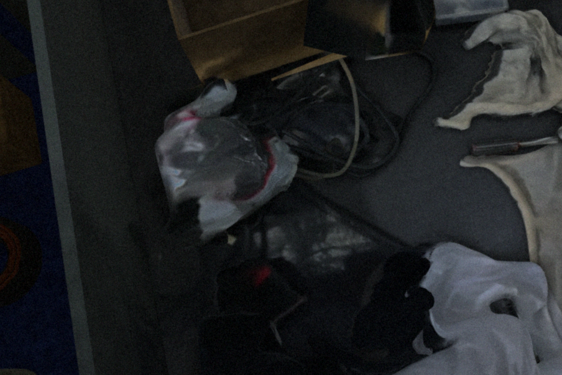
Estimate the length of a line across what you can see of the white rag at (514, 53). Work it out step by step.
Physical span ≈ 15.7 cm
Edge pixels: (509, 9), (522, 114)
Apparent span = √((522 − 509)² + (114 − 9)²) = 106 px
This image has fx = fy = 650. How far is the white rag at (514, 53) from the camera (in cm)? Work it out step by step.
Distance = focal length × physical span / apparent span = 650 × 15.7 / 106 = 96.3 cm
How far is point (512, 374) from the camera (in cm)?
70.6
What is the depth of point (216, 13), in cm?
96.4
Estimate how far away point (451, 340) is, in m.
0.759
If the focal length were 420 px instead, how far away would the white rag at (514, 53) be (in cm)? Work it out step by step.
Distance = focal length × physical span / apparent span = 420 × 15.7 / 106 = 62.2 cm
